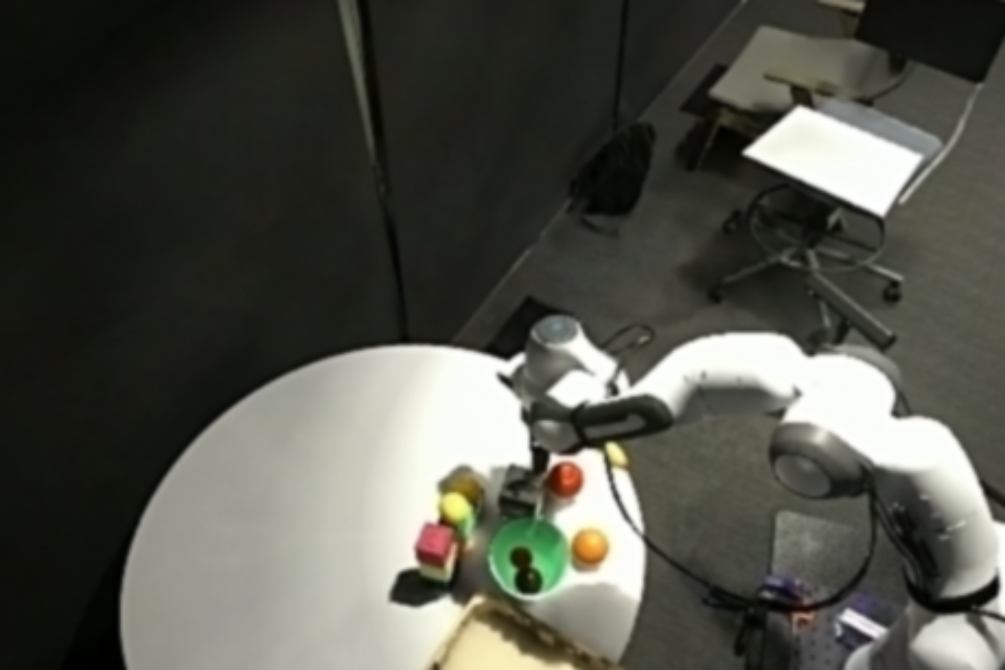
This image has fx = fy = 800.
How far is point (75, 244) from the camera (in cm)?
140.5
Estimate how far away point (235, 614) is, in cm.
147.3
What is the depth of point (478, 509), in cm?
158.5
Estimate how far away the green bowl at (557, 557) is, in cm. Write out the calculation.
Actual span ≈ 15.1 cm
Opposite edges: (501, 585), (559, 527)
Span in the image = √((559 − 501)² + (585 − 527)²) = 82 px
Depth = focal length × actual span / span in the image = 800 × 15.1 / 82 = 147.3 cm
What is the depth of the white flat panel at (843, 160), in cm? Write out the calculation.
Actual span ≈ 46.4 cm
Opposite edges: (773, 129), (901, 186)
Span in the image = √((901 − 773)² + (186 − 129)²) = 140 px
Depth = focal length × actual span / span in the image = 800 × 46.4 / 140 = 265.1 cm
